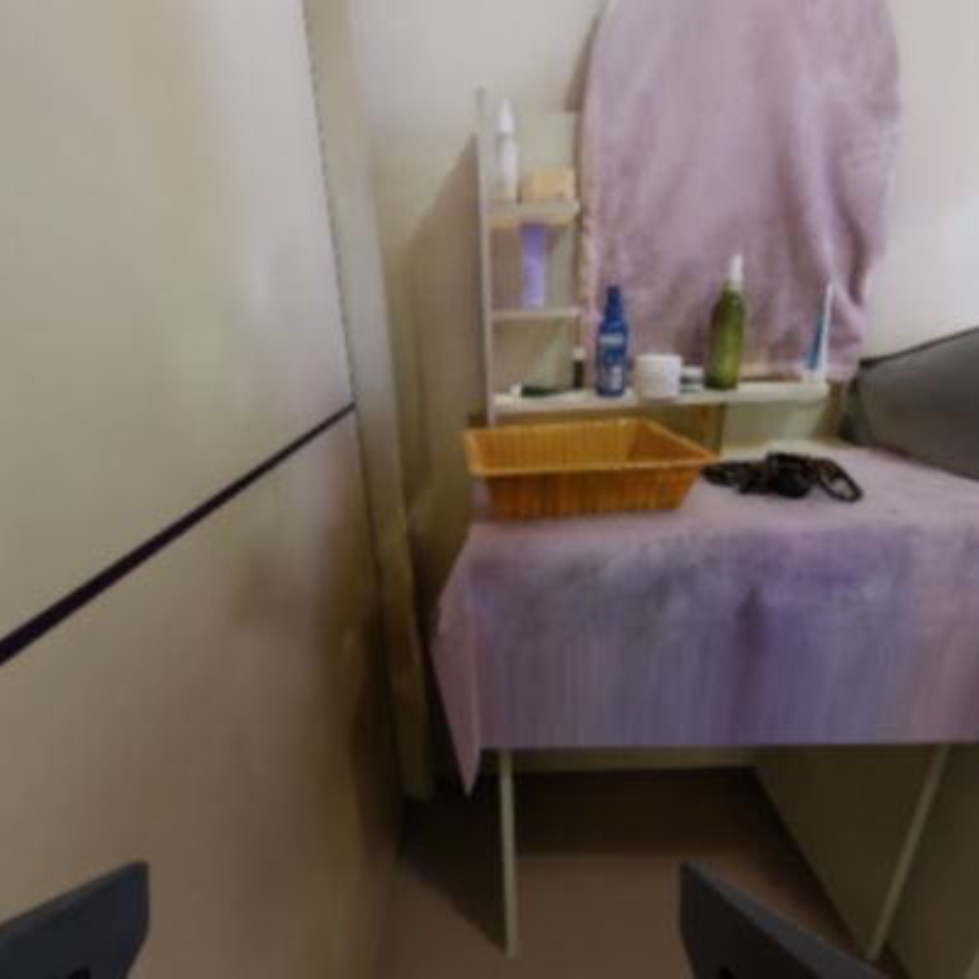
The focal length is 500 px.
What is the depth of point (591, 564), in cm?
53.2
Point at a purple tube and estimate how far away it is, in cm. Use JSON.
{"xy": [529, 248], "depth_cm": 67.5}
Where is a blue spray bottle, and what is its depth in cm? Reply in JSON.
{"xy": [613, 385], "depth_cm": 70.5}
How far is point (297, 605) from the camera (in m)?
0.524
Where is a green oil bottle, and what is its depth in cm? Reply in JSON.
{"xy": [725, 307], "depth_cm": 67.4}
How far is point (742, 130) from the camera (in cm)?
65.9
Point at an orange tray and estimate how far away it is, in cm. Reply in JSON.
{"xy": [640, 476], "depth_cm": 53.3}
